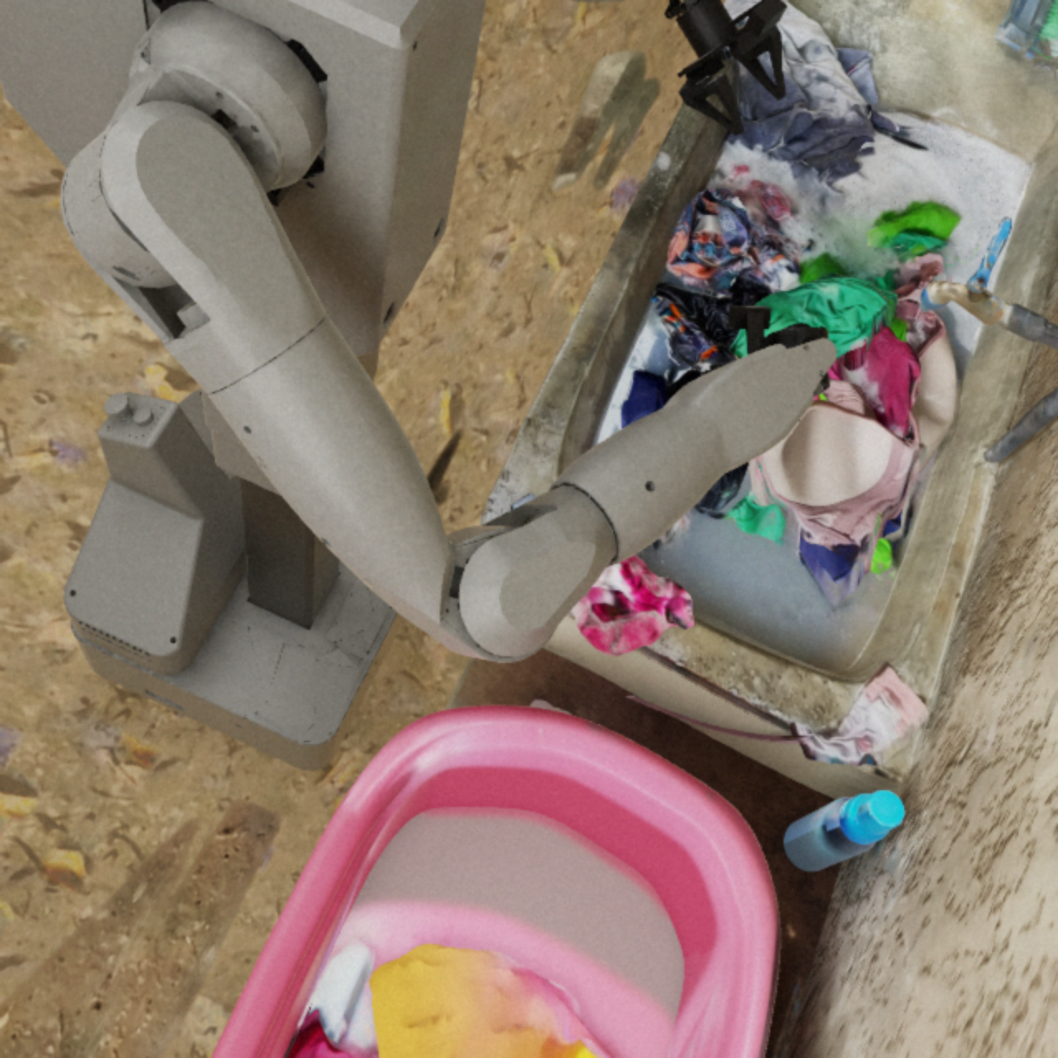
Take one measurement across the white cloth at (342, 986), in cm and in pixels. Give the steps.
Actual span ≈ 3.9 cm
Opposite edges: (324, 977), (360, 995)
Span in pixels = √((360 - 324)² + (995 - 977)²) = 40 px
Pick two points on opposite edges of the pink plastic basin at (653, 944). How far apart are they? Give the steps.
Actual span ≈ 45.6 cm
Opposite edges: (297, 881), (772, 881)
Span in pixels = 772 - 297 = 475 px
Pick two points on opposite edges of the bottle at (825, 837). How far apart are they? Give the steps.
Actual span ≈ 6.0 cm
Opposite edges: (812, 811), (838, 862)
Span in pixels = √((838 - 812)² + (862 - 811)²) = 57 px
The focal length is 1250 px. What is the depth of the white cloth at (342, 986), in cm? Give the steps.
Distance from the camera = focal length × actual span / span in pixels = 1250 × 3.9 / 40 = 121.9 cm
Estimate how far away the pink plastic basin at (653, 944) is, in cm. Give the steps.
Distance from the camera = focal length × actual span / span in pixels = 1250 × 45.6 / 475 = 120.0 cm
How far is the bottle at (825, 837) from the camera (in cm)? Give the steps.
Distance from the camera = focal length × actual span / span in pixels = 1250 × 6.0 / 57 = 131.6 cm
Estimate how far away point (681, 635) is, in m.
1.385
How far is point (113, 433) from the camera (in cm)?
185.9
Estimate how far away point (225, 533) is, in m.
2.063
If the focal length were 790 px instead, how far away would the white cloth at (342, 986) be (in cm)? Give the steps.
Distance from the camera = focal length × actual span / span in pixels = 790 × 3.9 / 40 = 77.0 cm
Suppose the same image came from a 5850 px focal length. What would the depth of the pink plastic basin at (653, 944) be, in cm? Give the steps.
Distance from the camera = focal length × actual span / span in pixels = 5850 × 45.6 / 475 = 561.6 cm
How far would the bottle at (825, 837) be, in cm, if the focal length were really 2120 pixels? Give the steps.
Distance from the camera = focal length × actual span / span in pixels = 2120 × 6.0 / 57 = 223.2 cm
